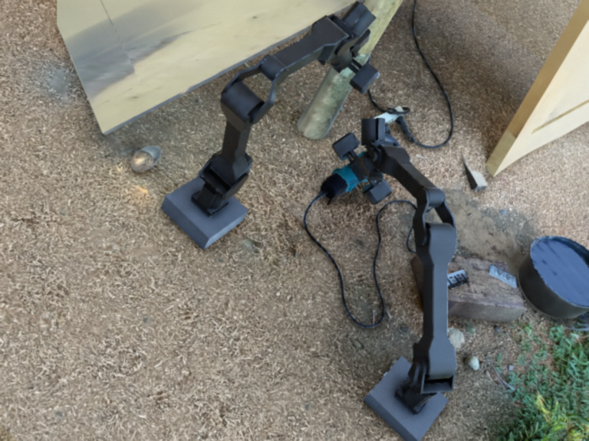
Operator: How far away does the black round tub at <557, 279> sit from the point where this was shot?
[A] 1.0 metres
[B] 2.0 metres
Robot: B
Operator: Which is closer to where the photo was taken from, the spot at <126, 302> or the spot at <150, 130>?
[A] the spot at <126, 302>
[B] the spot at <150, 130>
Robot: A
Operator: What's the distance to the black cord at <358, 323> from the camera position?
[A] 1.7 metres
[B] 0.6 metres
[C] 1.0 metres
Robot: A
